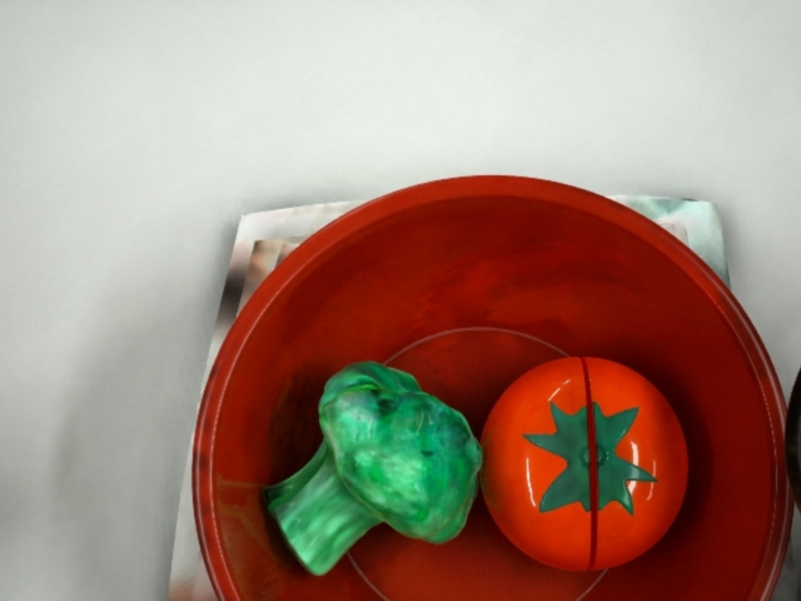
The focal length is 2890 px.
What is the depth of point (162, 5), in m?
0.85
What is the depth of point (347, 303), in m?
0.81
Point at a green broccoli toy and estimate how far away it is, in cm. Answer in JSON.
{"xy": [348, 376], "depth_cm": 79.1}
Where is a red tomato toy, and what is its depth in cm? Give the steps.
Pixel: (545, 427)
Endpoints: (532, 369), (537, 560)
Apparent size = √((537 - 532)² + (560 - 369)²) = 191 px
True size ≈ 5.3 cm
Depth = focal length · true size / apparent size = 2890 · 5.3 / 191 = 80.2 cm
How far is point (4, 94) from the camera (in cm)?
85.1
